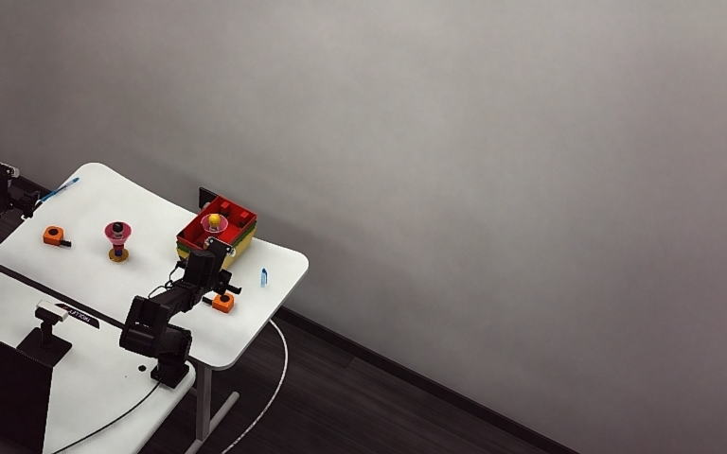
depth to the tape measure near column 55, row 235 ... 4.14 metres
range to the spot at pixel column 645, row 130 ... 3.77 metres
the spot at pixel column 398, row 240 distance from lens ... 4.44 metres
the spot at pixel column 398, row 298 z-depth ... 4.59 metres
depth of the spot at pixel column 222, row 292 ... 3.83 metres
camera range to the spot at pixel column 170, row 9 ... 4.36 metres
